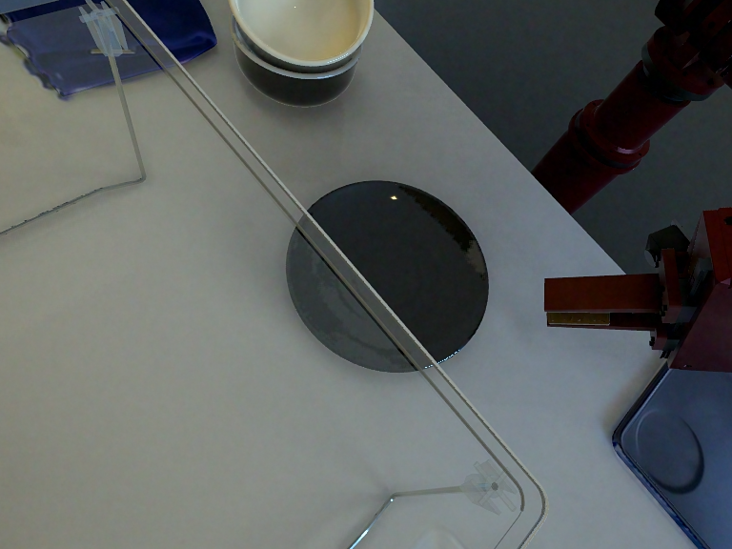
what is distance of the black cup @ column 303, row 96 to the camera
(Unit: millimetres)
347 millimeters
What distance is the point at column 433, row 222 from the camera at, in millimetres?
344 millimeters
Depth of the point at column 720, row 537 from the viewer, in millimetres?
300 millimeters
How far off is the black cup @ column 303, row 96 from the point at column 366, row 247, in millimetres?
133 millimeters
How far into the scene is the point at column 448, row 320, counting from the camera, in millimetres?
314 millimeters
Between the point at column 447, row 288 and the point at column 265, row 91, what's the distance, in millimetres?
216 millimeters
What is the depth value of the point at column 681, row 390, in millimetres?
343 millimeters
